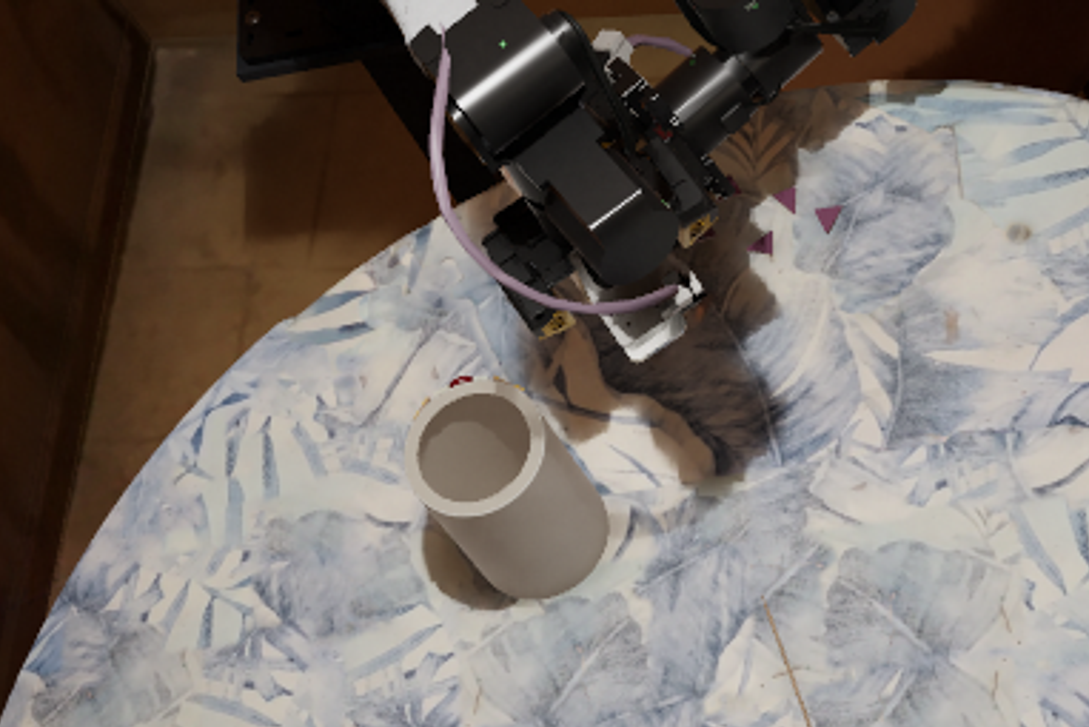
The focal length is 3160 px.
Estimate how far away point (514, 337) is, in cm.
222.3
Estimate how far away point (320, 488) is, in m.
2.218
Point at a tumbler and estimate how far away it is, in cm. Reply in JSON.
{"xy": [488, 451], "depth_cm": 212.6}
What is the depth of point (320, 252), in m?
3.205
